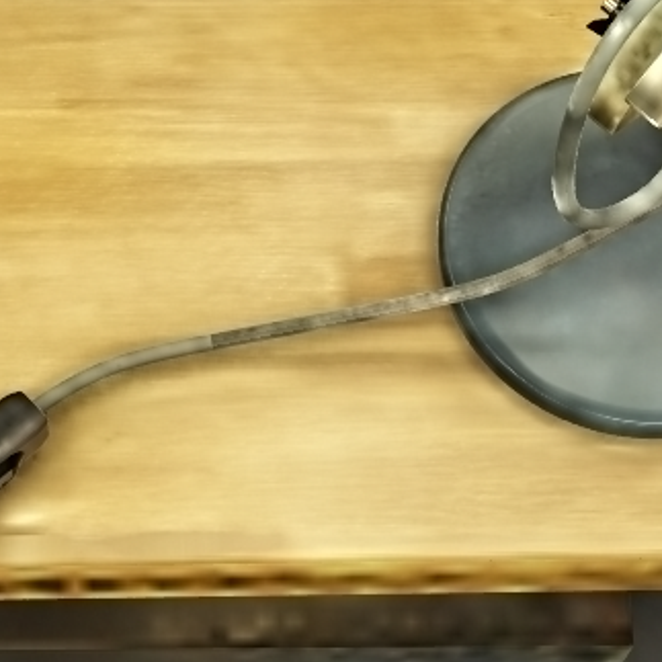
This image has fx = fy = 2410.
What's the camera's distance to the lamp cable @ (x=505, y=279) in centimetres? Leave out the unit. -> 84.8
What's the camera's distance to pixel (x=585, y=417) in centimetres? Leave out the unit. -> 87.1
What's the camera's distance to pixel (x=164, y=130) in centimetres? Leave out the unit. -> 91.6
What's the camera's distance to pixel (x=484, y=31) in centimetres? Leave out the unit. -> 94.4
